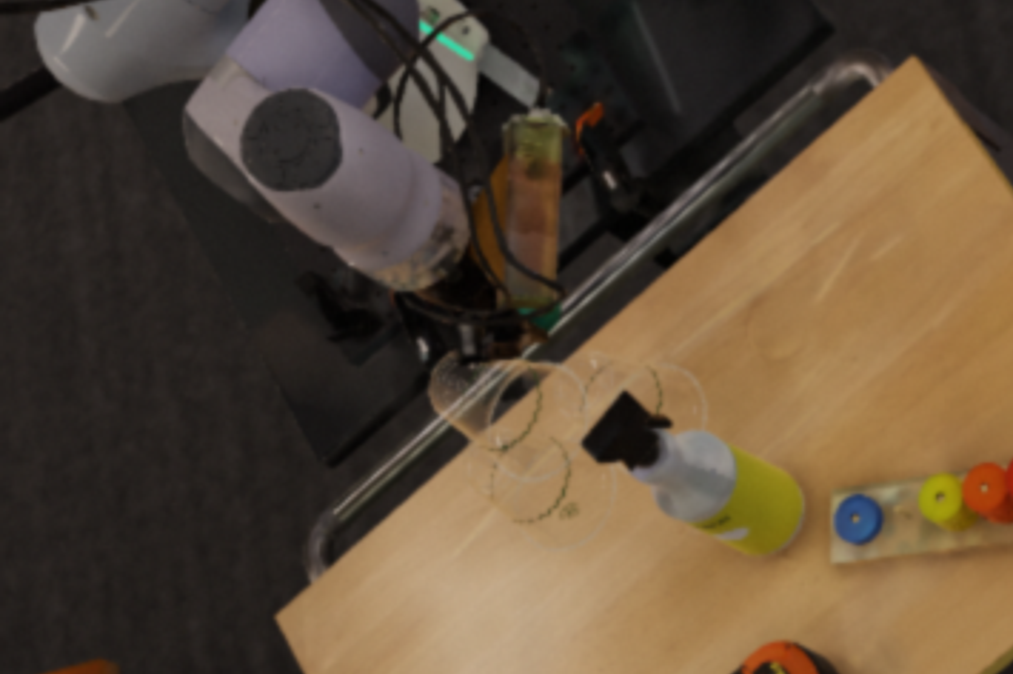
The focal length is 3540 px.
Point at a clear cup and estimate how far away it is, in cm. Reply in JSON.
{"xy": [497, 401], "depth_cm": 262.0}
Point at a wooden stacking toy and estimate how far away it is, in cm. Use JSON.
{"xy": [920, 541], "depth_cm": 263.1}
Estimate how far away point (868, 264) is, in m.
2.735
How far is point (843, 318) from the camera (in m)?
2.733
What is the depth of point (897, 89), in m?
2.767
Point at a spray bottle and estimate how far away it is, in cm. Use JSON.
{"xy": [726, 506], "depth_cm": 261.0}
